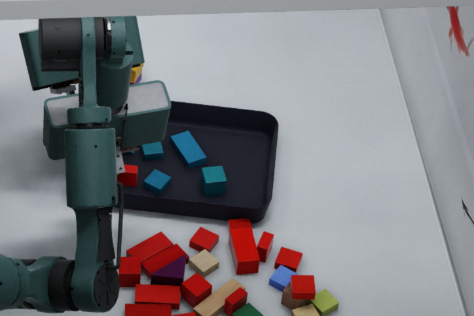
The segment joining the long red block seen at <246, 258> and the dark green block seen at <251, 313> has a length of 8 cm.
